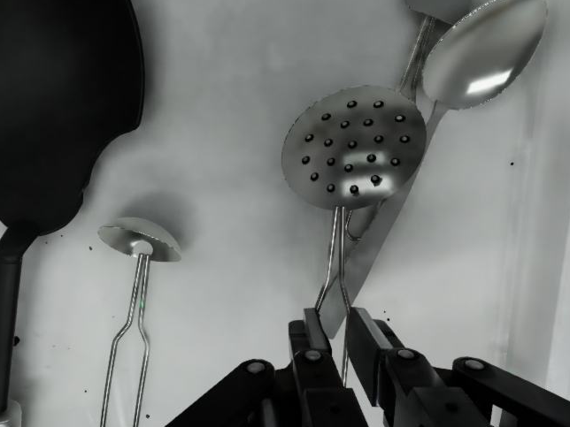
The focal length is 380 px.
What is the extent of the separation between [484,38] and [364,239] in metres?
0.098

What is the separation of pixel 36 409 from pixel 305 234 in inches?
6.55

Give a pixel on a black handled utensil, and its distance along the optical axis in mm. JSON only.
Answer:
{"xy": [26, 150], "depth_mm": 161}

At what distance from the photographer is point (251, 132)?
0.175 metres

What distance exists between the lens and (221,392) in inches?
3.99

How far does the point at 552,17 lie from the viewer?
0.570 ft

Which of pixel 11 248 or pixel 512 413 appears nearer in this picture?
pixel 512 413

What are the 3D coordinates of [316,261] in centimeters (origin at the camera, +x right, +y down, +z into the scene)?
(1.6, 2.4, 19.3)

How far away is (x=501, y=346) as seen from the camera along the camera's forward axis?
21.6 cm

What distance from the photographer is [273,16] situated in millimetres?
165

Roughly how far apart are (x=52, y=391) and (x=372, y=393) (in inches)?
6.43

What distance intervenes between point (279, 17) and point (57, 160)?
11.4cm

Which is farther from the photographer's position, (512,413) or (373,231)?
(373,231)

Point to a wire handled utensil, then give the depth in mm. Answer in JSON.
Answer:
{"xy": [304, 124], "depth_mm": 131}

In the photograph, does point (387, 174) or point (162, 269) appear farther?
point (162, 269)

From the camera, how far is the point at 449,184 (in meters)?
0.192

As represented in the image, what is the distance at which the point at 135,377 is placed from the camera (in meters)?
0.194

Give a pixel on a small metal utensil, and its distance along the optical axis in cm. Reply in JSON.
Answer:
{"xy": [141, 230], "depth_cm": 14.9}

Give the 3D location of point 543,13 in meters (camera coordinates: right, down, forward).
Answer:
(0.098, -0.076, 0.153)

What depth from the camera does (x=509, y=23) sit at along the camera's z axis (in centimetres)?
15.8
